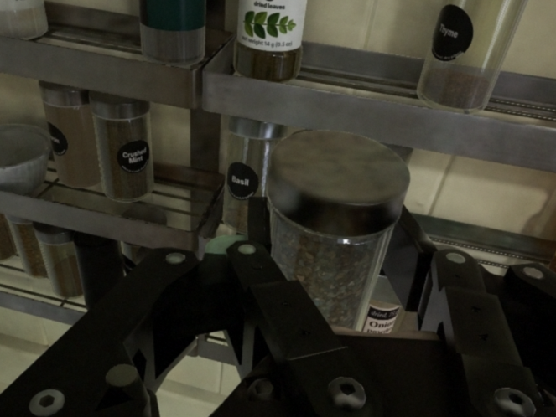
Between the jar located at (119, 151) and the round grey container located at (5, 164), the lens is nearest to the jar.
Looking through the camera, the surface at (366, 188) is about 13.6 cm away.
The straight-line distance between the surface at (366, 188) and the round grey container located at (5, 164) is 38.2 cm.
From where the picture was taken, the surface at (491, 345) is about 9.1 cm away.
The distance from the camera to the surface at (267, 401) is 8.1 cm.
By my estimate, the surface at (128, 286) is 10.3 cm from the camera.
The surface at (271, 401) lies at roughly 8.1 cm from the camera.
In this photo, of the surface at (390, 337) and the surface at (146, 396), the one closer to the camera is the surface at (146, 396).
